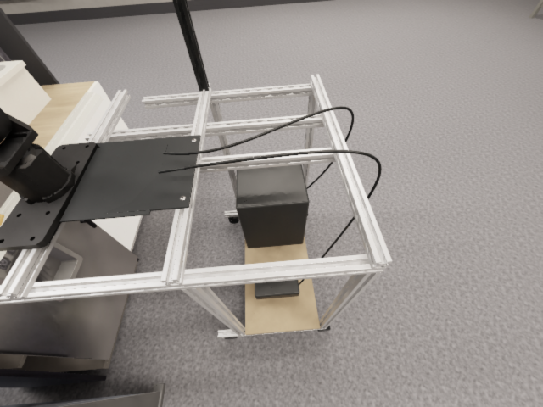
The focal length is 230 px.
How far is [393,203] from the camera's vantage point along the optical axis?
1047 mm

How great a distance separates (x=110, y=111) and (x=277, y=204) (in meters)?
0.439

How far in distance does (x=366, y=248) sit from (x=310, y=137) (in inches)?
17.76

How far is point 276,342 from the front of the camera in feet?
2.473

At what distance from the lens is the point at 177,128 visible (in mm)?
488

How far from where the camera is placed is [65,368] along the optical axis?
71.4cm

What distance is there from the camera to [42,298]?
0.968 ft

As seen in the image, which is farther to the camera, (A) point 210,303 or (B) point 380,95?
(B) point 380,95

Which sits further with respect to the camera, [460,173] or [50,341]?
[460,173]

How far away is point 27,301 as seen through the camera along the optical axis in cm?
30.2

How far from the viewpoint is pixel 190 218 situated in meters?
0.341

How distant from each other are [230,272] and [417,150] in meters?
1.304

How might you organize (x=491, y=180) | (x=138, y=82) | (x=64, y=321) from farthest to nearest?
1. (x=138, y=82)
2. (x=491, y=180)
3. (x=64, y=321)

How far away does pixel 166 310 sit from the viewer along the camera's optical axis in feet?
2.704

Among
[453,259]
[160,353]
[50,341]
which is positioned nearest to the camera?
[50,341]

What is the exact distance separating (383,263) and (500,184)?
1236 millimetres

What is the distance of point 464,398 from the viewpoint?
0.655 metres

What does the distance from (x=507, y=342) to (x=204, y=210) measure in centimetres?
117.0

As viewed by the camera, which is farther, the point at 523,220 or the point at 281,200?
the point at 523,220

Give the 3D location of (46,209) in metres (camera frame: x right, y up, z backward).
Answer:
(-0.317, -0.009, -0.329)

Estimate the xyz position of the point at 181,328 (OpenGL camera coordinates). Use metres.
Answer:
(-0.305, -0.423, -0.789)

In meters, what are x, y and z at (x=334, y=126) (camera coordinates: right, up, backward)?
(0.119, 0.144, -0.438)

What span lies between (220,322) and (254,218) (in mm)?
397
